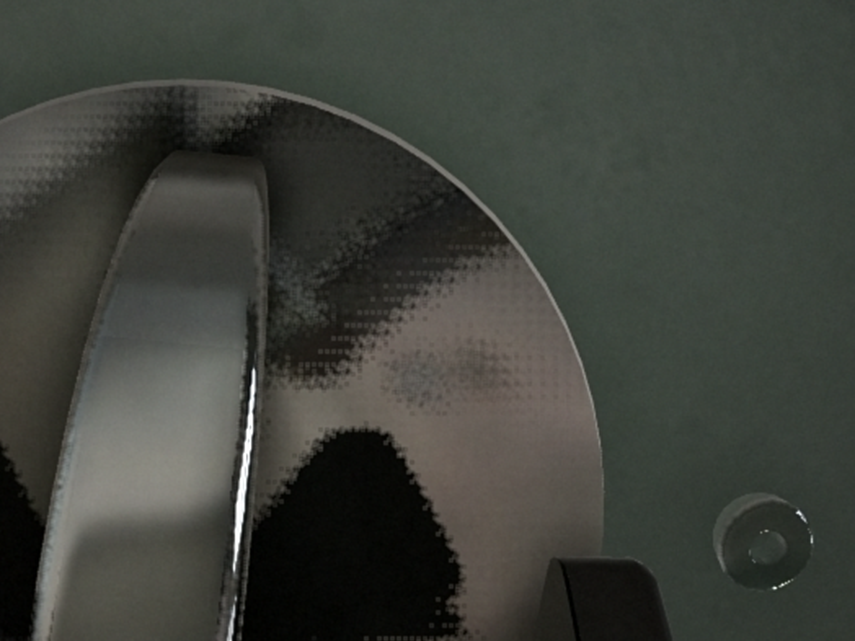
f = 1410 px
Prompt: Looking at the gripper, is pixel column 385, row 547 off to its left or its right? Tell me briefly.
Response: Right!

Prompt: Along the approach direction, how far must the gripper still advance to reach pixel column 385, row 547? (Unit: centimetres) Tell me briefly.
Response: Around 1.1 cm forward.

